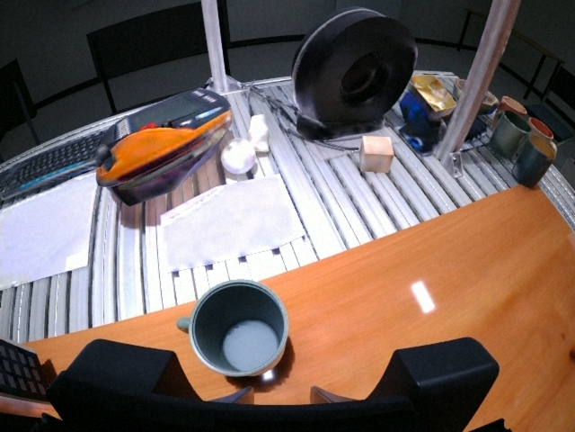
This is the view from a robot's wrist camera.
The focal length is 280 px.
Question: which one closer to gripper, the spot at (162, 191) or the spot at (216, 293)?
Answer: The spot at (216, 293)

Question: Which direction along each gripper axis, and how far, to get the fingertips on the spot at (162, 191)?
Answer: Left: 16.9cm, up: 6.8cm, forward: 26.7cm

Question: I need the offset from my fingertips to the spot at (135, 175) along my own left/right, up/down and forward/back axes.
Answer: Left: 17.9cm, up: 9.7cm, forward: 21.0cm

